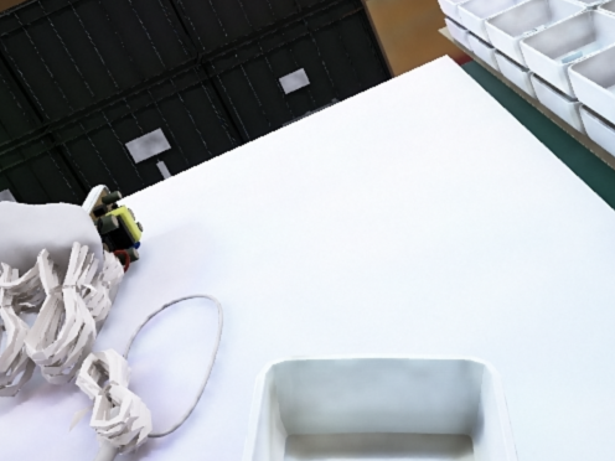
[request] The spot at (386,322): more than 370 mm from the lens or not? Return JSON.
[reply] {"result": false}
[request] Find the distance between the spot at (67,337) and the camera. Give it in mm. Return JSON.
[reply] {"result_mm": 329}
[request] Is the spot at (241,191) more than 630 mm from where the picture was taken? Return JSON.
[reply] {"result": false}
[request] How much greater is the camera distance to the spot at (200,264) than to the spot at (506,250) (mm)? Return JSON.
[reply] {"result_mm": 109}
